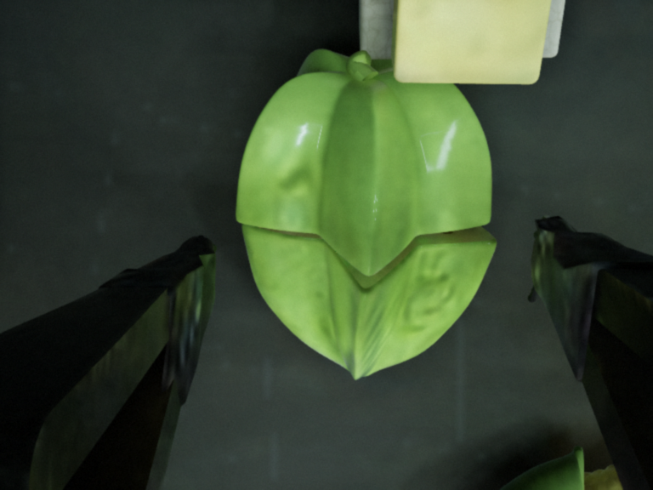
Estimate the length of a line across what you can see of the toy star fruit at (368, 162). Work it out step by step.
Real size ≈ 4.8 cm
Endpoints: (257, 118), (491, 212)
Size in pixels = sqrt((491 - 257)^2 + (212 - 118)^2) = 252 px
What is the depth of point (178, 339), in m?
0.131
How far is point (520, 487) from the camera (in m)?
0.219
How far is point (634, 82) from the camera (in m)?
0.171
